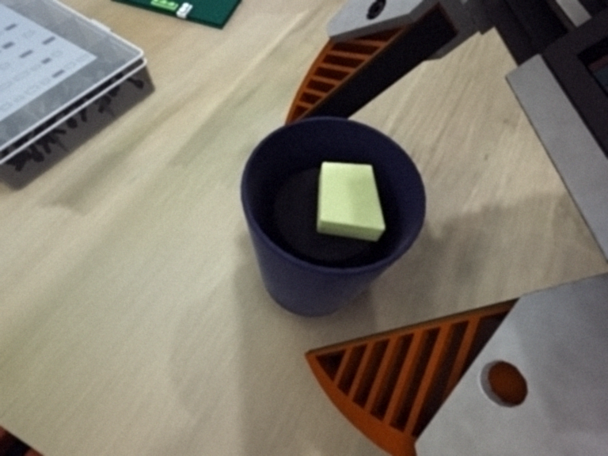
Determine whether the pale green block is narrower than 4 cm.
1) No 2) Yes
2
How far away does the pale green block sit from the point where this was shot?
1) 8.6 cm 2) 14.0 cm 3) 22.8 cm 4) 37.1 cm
2
